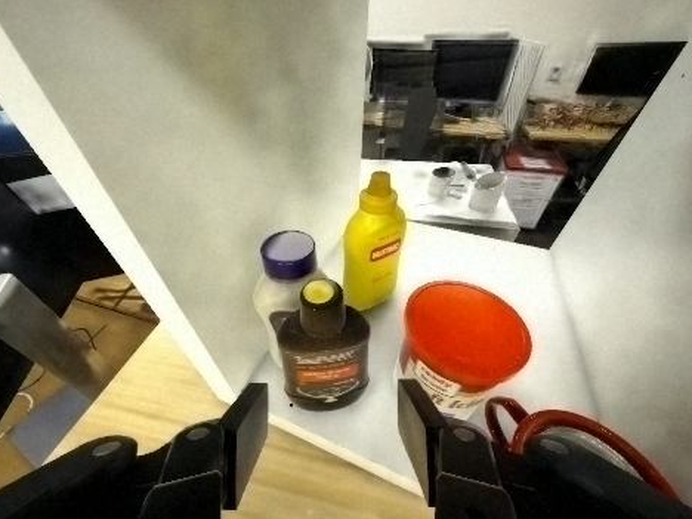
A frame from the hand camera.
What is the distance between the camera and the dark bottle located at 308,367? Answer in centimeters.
Looks like 20.8 cm.
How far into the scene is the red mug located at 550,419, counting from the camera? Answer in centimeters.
Maybe 19.7 cm.
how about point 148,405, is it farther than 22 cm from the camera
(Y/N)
Y
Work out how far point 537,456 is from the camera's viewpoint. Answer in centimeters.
Somewhere near 6.2 cm.
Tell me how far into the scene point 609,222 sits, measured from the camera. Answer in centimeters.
It's roughly 32.8 cm from the lens.
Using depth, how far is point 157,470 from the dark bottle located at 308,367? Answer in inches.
Best guess: 5.9 in.
